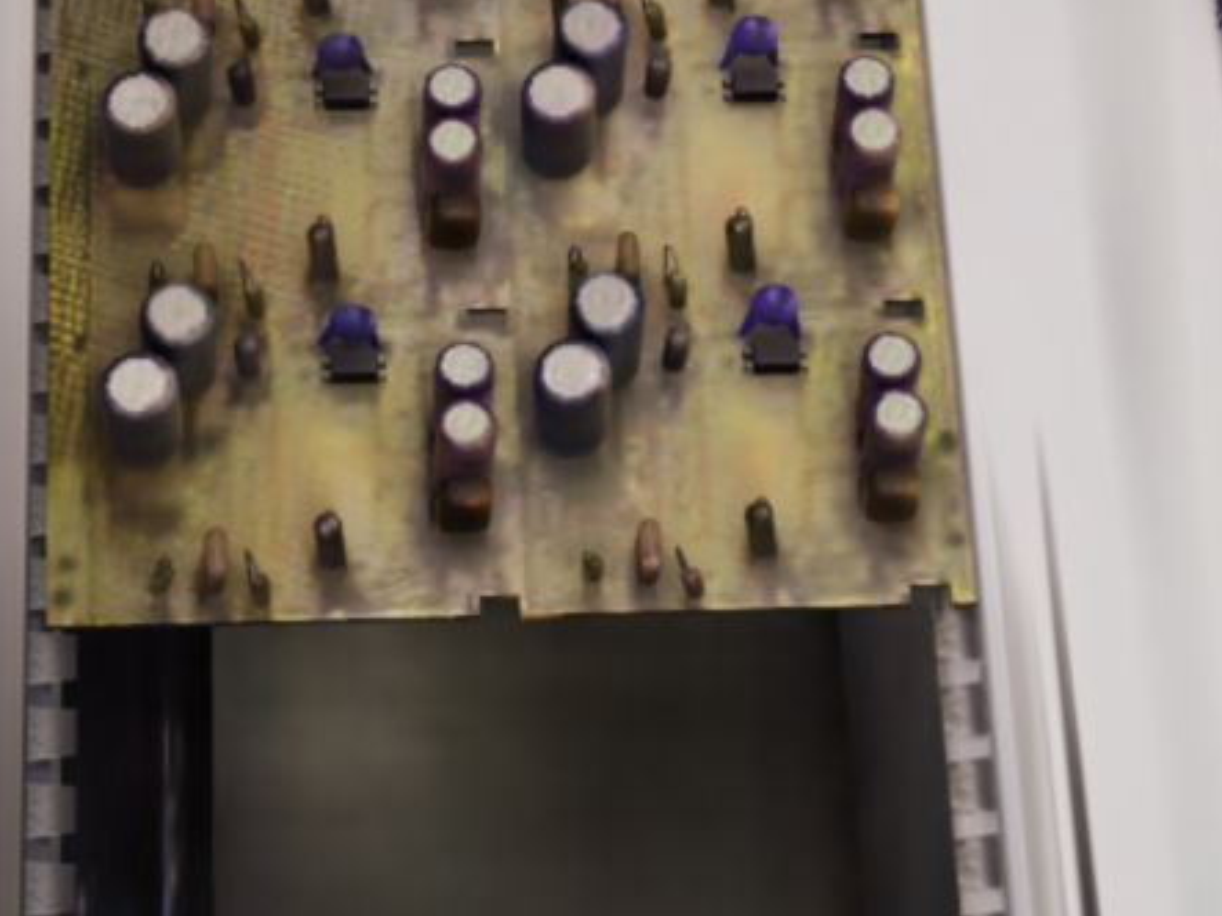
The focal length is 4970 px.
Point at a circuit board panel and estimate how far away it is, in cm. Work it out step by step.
Position in the image: (191, 62)
Edges: (50, 191), (934, 169)
Size in the image = sqrt((934 - 50)^2 + (191 - 169)^2) = 884 px
True size: about 14.4 cm
Depth = focal length * true size / size in the image = 4970 * 14.4 / 884 = 81.0 cm
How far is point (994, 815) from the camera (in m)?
0.761
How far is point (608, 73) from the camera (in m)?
0.806
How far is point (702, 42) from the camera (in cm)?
82.6
